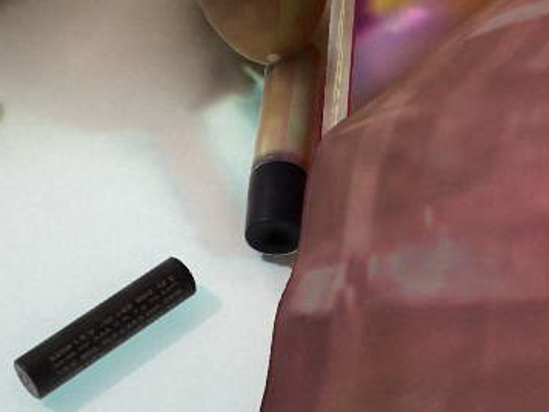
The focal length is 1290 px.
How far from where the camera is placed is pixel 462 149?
15.6cm

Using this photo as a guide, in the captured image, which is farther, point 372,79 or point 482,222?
point 372,79

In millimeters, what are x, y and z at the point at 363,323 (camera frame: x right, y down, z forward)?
(11, 15, 158)

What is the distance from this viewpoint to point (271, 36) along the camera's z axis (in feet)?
1.04

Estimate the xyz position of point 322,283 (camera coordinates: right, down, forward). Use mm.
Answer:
(6, 10, 167)

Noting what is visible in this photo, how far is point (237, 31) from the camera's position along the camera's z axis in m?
0.32

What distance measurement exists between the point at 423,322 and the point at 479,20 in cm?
5.8

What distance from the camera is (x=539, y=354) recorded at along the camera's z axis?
13.7 cm

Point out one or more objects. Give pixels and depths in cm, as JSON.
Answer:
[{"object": "black battery", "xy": [176, 288], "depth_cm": 28.6}, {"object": "brown tube", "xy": [276, 129], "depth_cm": 30.8}]

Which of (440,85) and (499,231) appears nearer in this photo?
(499,231)

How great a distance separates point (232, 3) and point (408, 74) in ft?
0.45

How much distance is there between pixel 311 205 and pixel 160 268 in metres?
0.11

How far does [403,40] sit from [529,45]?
0.102 feet

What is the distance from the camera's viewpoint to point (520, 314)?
0.14 meters

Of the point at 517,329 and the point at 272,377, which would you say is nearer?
the point at 517,329

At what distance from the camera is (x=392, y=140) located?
167mm

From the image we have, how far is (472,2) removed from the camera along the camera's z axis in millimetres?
201

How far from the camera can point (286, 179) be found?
299mm
